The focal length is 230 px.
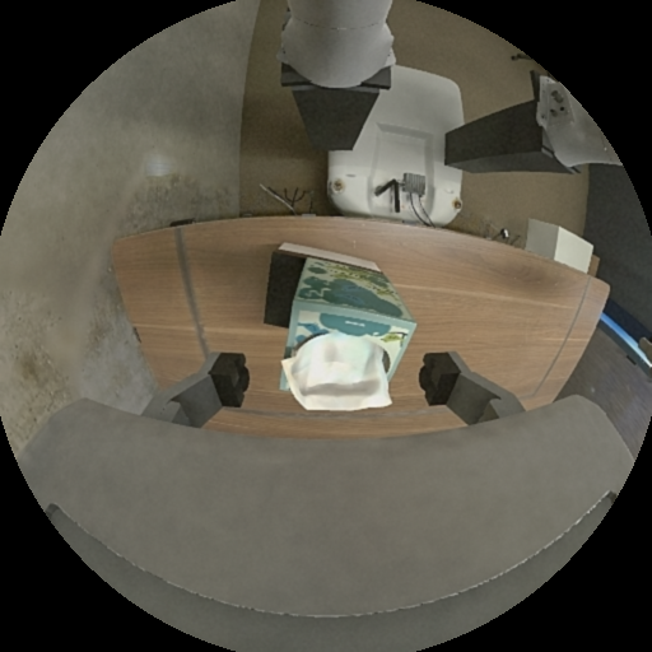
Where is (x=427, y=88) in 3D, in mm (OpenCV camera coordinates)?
(387, -909, 492)

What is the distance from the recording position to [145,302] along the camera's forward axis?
42.1cm

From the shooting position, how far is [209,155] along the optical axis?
67.9cm

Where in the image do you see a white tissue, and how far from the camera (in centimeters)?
[310,376], 19.0 centimeters

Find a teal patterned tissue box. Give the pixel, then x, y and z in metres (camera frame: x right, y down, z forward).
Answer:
(326, 297), at (0.001, -0.025, 0.203)

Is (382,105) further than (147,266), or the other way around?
(382,105)

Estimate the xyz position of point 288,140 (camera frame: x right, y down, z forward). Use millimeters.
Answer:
(-191, -943, 913)

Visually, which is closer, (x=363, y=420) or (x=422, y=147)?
(x=363, y=420)

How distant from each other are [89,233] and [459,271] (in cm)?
75.9

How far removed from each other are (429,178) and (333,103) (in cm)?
59.5

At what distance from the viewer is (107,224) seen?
0.325 m

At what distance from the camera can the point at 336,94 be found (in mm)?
248

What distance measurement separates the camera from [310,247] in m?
0.366

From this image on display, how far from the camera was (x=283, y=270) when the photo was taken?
30.7 cm

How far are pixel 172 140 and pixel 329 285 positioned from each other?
2.466 ft

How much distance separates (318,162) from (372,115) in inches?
17.66

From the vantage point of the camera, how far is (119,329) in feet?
1.349

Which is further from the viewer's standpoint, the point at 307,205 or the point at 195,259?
the point at 307,205

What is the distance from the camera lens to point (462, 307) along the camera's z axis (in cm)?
41.8
